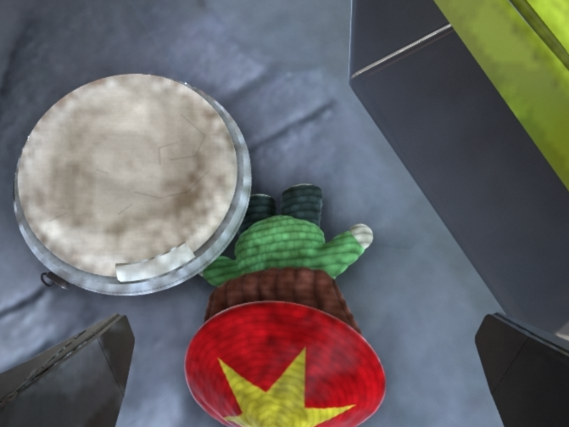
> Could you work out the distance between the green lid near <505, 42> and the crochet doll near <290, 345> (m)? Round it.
About 0.11m.
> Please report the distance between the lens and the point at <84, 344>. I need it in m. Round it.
Roughly 0.10m from the viewpoint.
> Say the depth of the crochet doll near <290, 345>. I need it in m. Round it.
It's 0.17m away.
